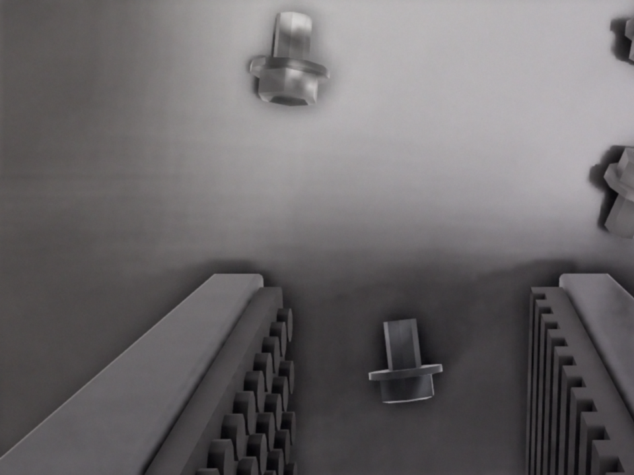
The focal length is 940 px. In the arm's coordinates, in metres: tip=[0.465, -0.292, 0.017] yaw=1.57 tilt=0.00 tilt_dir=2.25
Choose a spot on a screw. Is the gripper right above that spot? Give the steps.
Screw: at (403, 352)
Going straight down, the gripper lands at: (411, 381)
Gap right in the image ≈ -0.001 m
Gap up in the image ≈ 0.002 m
Image right, in the arm's axes = (cos(yaw), sin(yaw)) = (cos(1.57), sin(1.57)) = (0.001, 1.000)
Image up, in the arm's axes = (-sin(yaw), cos(yaw)) = (-1.000, 0.001)
Move = gap right * image right + gap up * image up = -0.001 * (0.001, 1.000) + 0.002 * (-1.000, 0.001) = (-0.002, -0.001) m
Target = tip + move = (0.465, -0.292) + (-0.002, -0.001) = (0.463, -0.293) m
Distance to move = sqrt((-0.002)^2 + (-0.001)^2) = 0.002 m
Lined up (within 0.02 m)? 0.002 < 0.02, so yes
